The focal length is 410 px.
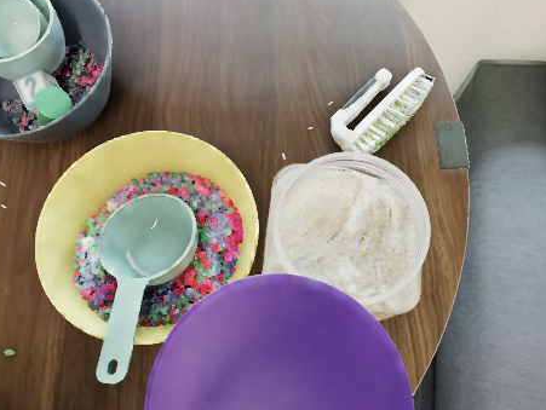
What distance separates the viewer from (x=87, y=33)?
442 mm

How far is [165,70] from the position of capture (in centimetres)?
45.3

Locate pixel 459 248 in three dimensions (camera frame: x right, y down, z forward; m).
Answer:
(0.173, 0.041, 0.373)

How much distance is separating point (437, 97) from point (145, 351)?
14.92 inches

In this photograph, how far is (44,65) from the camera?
0.40 meters

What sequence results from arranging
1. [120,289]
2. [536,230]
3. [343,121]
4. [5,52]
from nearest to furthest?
[120,289] < [343,121] < [5,52] < [536,230]

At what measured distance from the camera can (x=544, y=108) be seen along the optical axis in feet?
3.69

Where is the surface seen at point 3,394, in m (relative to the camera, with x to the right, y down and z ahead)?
(-0.237, 0.167, 0.348)

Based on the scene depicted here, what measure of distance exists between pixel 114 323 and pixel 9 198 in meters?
0.21

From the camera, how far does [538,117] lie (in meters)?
1.12

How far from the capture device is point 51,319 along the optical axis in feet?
1.21

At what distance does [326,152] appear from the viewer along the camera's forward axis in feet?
1.35

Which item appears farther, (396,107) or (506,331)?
(506,331)

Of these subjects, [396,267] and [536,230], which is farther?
[536,230]

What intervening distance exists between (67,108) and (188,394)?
322 mm

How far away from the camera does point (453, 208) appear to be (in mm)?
386

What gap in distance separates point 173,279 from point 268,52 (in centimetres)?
26.7
